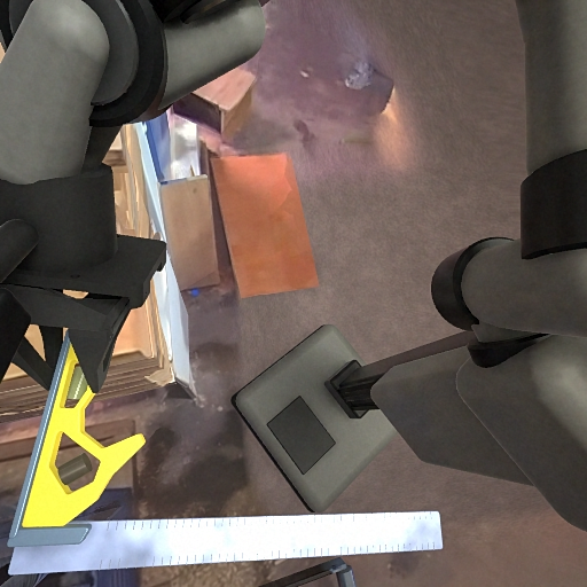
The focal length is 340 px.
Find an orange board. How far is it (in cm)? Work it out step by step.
Pixel: (280, 245)
Opposite edges: (226, 230), (303, 213)
Size in the image = sqrt((303 - 226)^2 + (230 - 213)^2) = 79 px
Real size: about 38.9 cm
Distance from the camera = focal length * real size / size in the image = 340 * 38.9 / 79 = 167.4 cm
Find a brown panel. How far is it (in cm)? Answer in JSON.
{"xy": [193, 255], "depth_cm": 129.3}
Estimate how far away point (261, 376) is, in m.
1.188
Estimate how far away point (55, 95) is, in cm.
12.0
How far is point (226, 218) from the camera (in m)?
1.555
